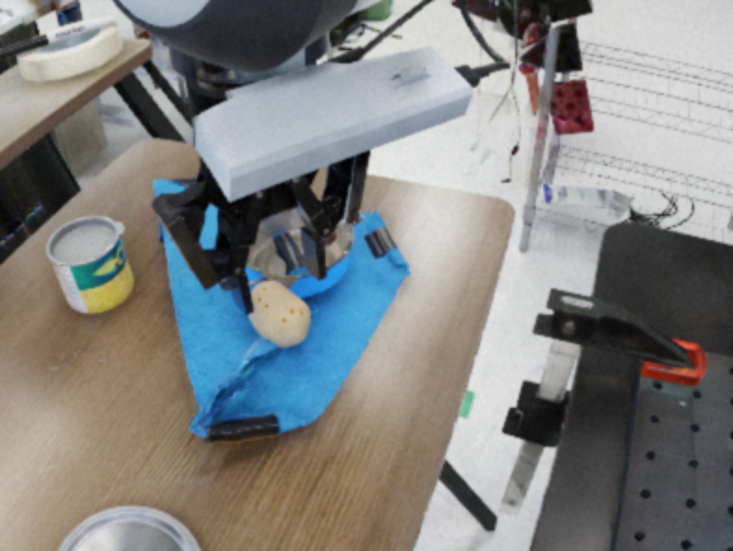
80 cm: is the tin can at (80, 291) farther than that from the camera? (Y/N) -> N.
What's the range from the camera to the cream tape roll at (92, 49), in centimeters? -> The depth is 56.7 cm.
How far into the scene is the potato at (281, 324), counting from the camera, in centimeters? -> I'd say 45.3 cm.
Could you tell me how far apart point (363, 157) and the tin can at (80, 291) really are, in centimeters? -> It's about 26.4 cm.
What's the camera's distance to point (266, 484), in centimeters? -> I'd estimate 39.6 cm.
i need the depth for point (199, 389)
Use centimeters. -> Looks like 43.5 cm.
Which of point (49, 282) or point (685, 322) is the shorter distance from the camera? -> Point (685, 322), it seems.
